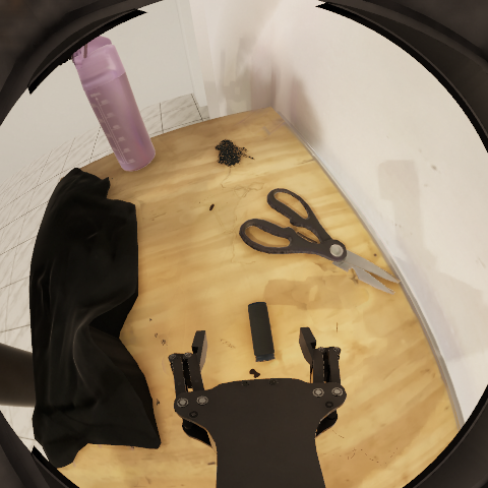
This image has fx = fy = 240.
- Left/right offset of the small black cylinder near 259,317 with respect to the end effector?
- Right: 0.4 inches
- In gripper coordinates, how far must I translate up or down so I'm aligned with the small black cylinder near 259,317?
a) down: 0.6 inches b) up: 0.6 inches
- a) down: 0.6 inches
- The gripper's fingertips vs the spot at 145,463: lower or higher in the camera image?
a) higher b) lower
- a) higher
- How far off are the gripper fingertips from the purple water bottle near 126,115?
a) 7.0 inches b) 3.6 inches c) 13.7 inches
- c) 13.7 inches
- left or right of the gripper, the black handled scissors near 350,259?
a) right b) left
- a) right
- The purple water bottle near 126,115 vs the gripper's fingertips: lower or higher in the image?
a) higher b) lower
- a) higher
